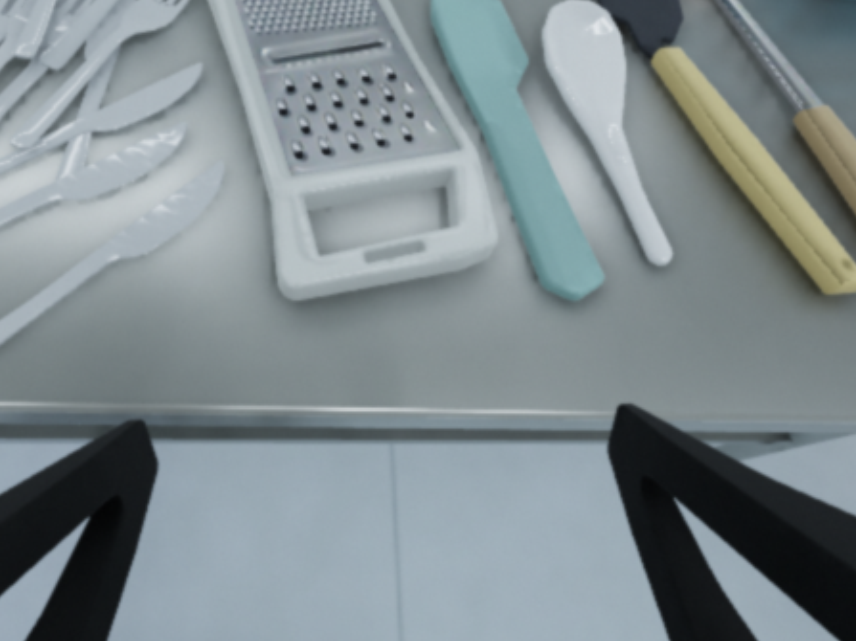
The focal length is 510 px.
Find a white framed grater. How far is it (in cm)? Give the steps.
Pixel: (374, 100)
Opposite edges: (250, 132), (436, 86)
Apparent size = √((436 − 250)² + (132 − 86)²) = 192 px
True size ≈ 11.0 cm
Depth = focal length × true size ÷ apparent size = 510 × 11.0 ÷ 192 = 29.2 cm
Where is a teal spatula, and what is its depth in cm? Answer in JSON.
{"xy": [462, 25], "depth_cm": 34.1}
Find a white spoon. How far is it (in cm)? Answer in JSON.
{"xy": [581, 46], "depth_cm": 35.6}
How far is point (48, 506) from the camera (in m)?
0.08
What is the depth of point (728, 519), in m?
0.07
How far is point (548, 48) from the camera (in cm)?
33.3
